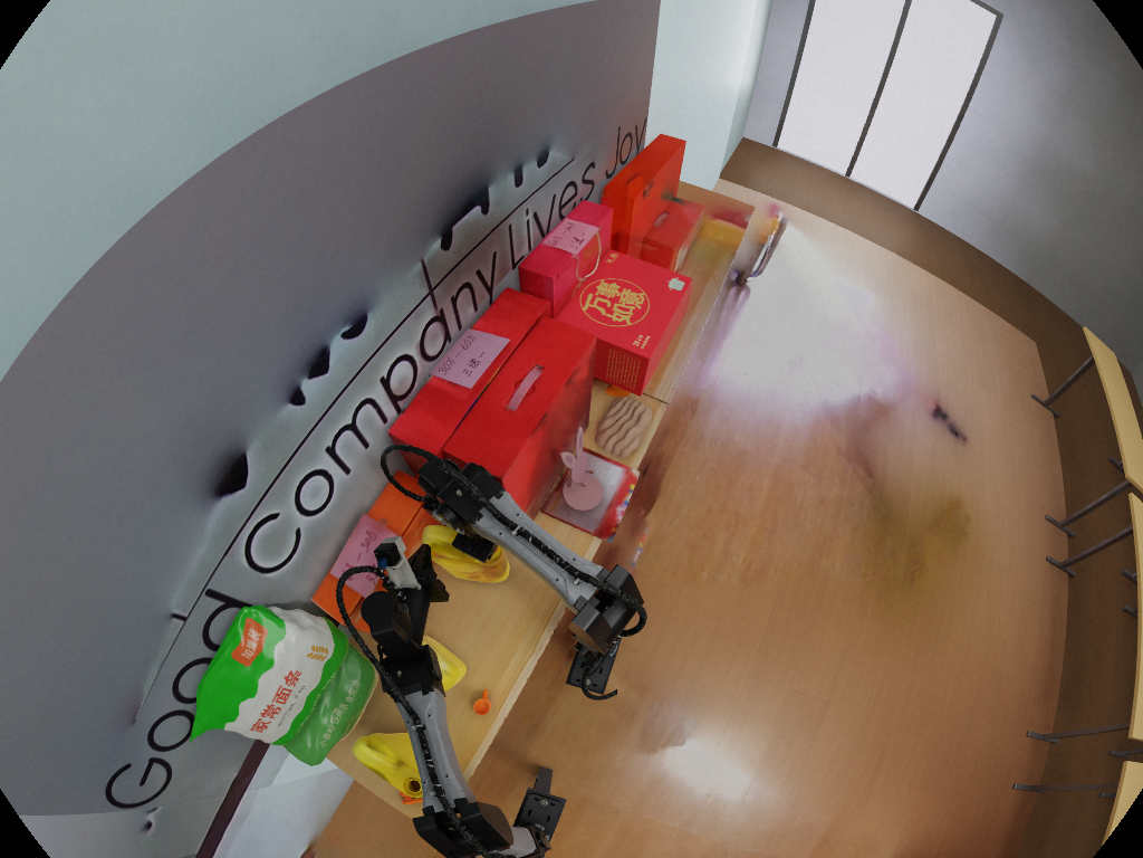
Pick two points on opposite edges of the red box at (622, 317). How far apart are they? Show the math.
True span ≈ 27.0 cm
Edge pixels: (575, 293), (669, 341)
Apparent span = √((669 − 575)² + (341 − 293)²) = 106 px
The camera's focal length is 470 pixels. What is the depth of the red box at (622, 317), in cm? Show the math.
Distance = focal length × true span / apparent span = 470 × 27.0 / 106 = 119.7 cm
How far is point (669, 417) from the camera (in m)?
2.048
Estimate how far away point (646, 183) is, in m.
1.224
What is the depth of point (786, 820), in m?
1.163
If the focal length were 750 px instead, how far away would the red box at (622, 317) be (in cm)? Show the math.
Distance = focal length × true span / apparent span = 750 × 27.0 / 106 = 191.0 cm
